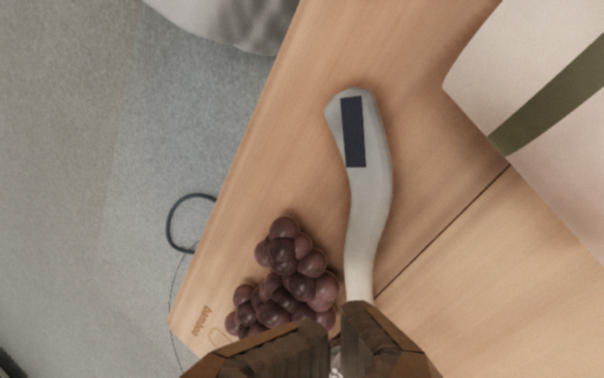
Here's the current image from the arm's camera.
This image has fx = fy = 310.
| the white brush near column 367, row 223 up/down from approach axis (gripper frame) | up 4.2 cm |
| fingertip centering move for pixel column 428, row 80 | right 5.6 cm, then up 12.3 cm |
| closest to fingertips between pixel column 458, row 185 and pixel column 333, row 274 | pixel column 333, row 274 |
| the white brush near column 367, row 223 lateral position vs fingertips | right 2.9 cm |
